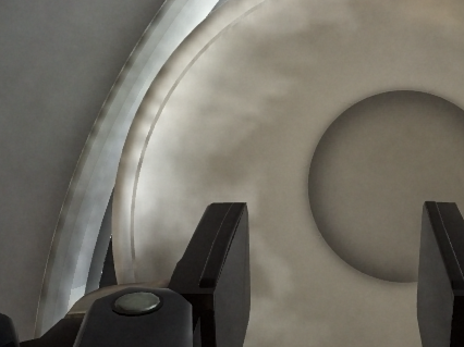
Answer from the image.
| claw alignment to pixel (50, 294) (m; positive means left and down) | [+0.087, +0.052] |
| remaining TCP advance to pixel (424, 193) (m) | 0.097 |
| gripper lateral delta to pixel (424, 193) (m; use signs: + is left) | -0.028 |
